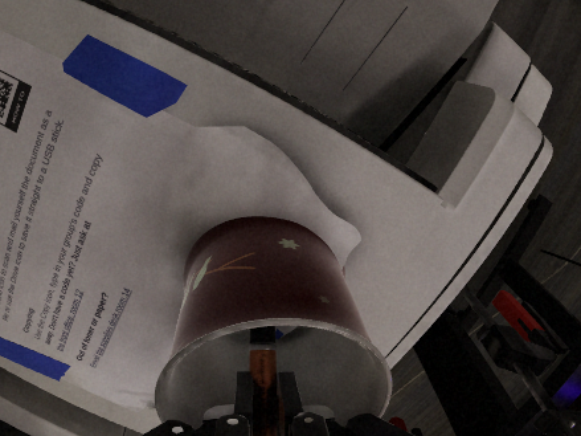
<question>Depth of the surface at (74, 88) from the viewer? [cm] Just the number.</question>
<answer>17.0</answer>
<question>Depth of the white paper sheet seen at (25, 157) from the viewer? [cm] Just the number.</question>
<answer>18.0</answer>
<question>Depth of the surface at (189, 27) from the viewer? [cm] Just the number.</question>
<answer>24.9</answer>
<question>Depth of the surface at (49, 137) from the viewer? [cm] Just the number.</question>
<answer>17.8</answer>
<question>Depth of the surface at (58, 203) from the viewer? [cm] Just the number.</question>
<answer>19.3</answer>
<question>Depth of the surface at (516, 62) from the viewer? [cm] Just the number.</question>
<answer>23.9</answer>
